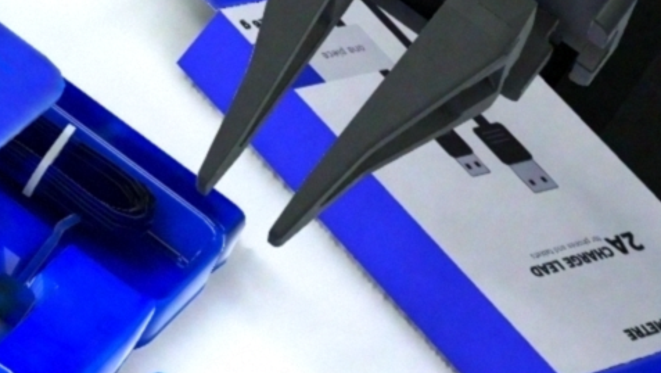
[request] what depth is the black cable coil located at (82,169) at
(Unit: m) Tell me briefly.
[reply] Somewhere near 1.18 m.
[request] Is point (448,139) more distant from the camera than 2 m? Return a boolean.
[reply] false
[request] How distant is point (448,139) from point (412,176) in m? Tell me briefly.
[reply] Roughly 0.03 m.
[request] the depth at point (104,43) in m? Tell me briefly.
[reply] 1.25 m from the camera.
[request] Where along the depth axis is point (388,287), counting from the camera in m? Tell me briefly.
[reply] 1.22 m, roughly.
